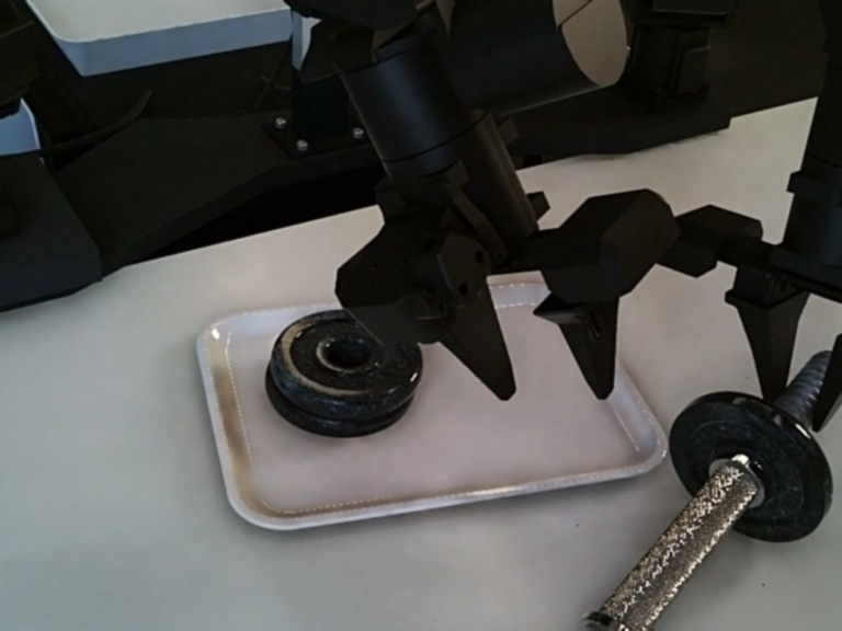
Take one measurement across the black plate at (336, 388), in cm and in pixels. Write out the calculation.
True size ≈ 9.1 cm
Edges: (277, 338), (409, 397)
Apparent size = sqrt((409 - 277)^2 + (397 - 338)^2) = 145 px
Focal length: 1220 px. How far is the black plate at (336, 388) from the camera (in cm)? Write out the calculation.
Depth = focal length * true size / apparent size = 1220 * 9.1 / 145 = 76.6 cm
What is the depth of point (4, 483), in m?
0.687
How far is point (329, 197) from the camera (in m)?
0.997
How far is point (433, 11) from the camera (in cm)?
52.7
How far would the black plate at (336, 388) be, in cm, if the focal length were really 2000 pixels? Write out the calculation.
Depth = focal length * true size / apparent size = 2000 * 9.1 / 145 = 125.5 cm
